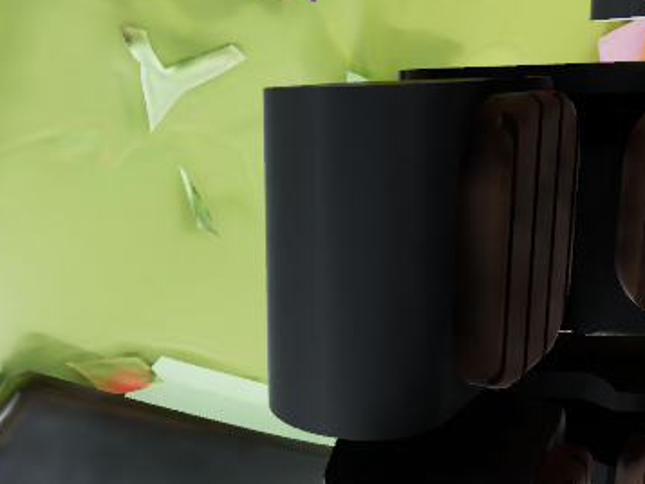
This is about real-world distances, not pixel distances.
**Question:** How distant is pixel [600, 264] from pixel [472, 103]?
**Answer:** roughly 1.0 inches

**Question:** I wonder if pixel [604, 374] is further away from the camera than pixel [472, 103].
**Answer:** yes

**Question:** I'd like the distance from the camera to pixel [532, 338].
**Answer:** Maybe 2.1 inches.

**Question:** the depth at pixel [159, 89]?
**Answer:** 8.5 inches, roughly.

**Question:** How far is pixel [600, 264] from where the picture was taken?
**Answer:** Close to 2.6 inches.

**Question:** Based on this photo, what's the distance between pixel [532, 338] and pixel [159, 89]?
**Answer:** Approximately 6.9 inches.

